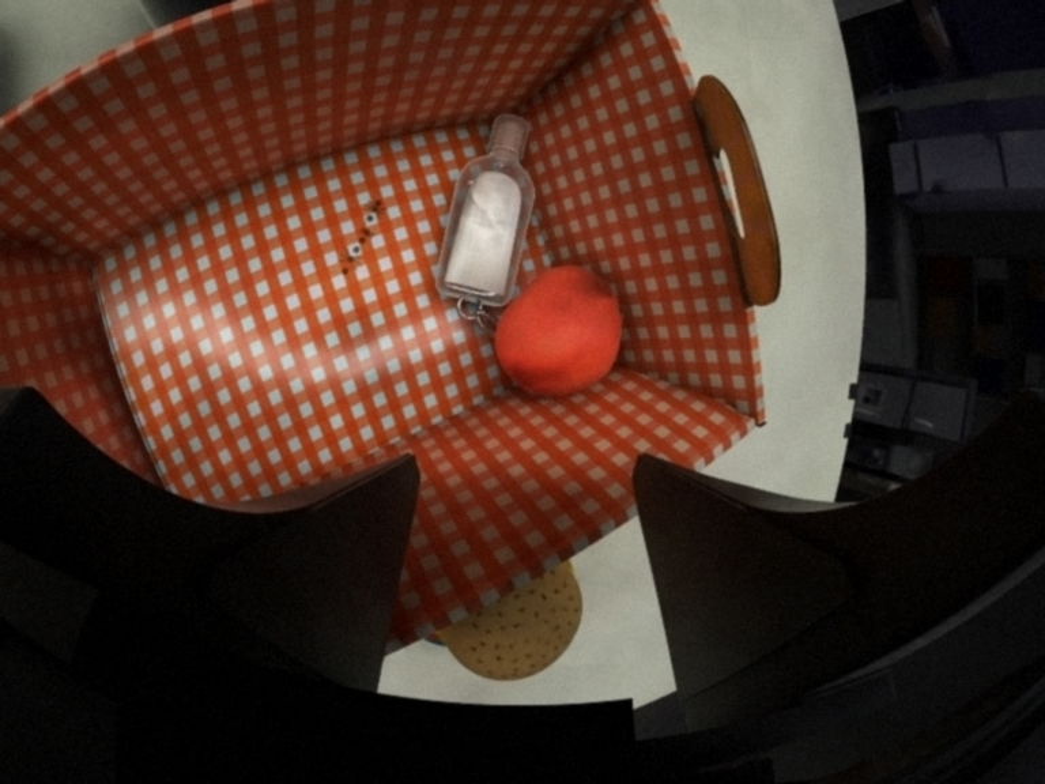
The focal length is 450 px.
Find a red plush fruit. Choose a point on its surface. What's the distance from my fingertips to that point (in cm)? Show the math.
Where the fingertips would meet: at (526, 465), depth ≈ 13.2 cm
Red plush fruit: at (539, 339), depth ≈ 15.9 cm
Forward = object depth - fingertip depth = 15.9 - 13.2 = 2.7 cm
Right of the fingertips ≈ 0.5 cm
Down from the fingertips ≈ -4.0 cm
Total distance = √(forward² + right² + down²) = √(2.7² + 0.5² + (-4.0)²) = 4.9 cm
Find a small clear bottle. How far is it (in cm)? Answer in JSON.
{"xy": [501, 211], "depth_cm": 18.0}
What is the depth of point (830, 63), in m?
0.338
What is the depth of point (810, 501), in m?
0.063
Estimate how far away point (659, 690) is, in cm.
33.3
